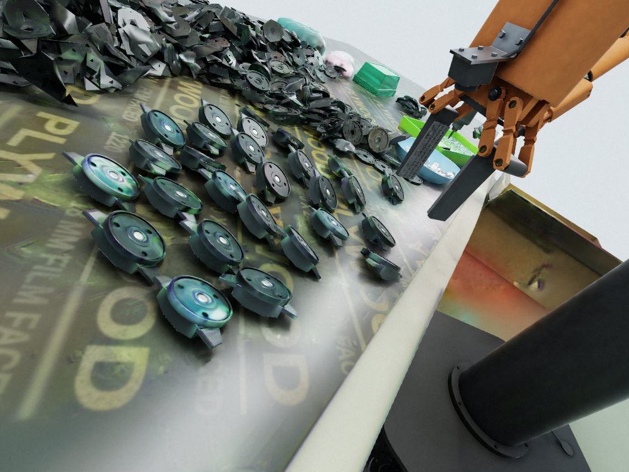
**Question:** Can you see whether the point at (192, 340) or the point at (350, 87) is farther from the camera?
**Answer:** The point at (350, 87).

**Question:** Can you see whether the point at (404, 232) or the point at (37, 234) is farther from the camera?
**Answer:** The point at (404, 232).

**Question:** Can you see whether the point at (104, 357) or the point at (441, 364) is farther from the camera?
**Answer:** The point at (441, 364).

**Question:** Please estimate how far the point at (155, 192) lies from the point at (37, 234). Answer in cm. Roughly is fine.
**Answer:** 8 centimeters.

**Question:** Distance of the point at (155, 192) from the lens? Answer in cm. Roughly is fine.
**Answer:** 25 centimeters.

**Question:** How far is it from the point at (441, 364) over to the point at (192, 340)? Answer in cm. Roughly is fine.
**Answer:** 68 centimeters.

